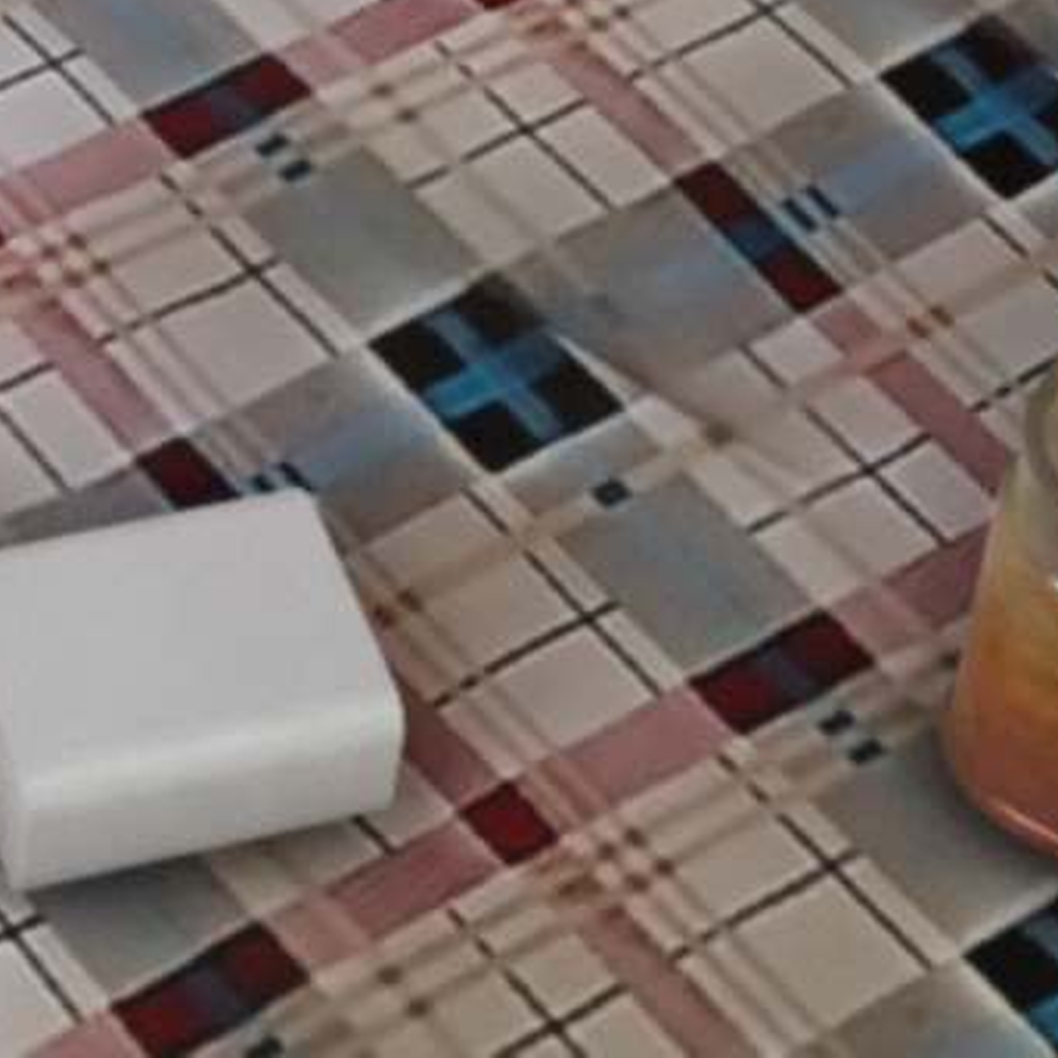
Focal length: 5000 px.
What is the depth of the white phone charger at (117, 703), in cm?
58.0
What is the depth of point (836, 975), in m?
0.572
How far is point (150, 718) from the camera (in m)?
0.565
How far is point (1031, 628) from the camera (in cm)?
56.0
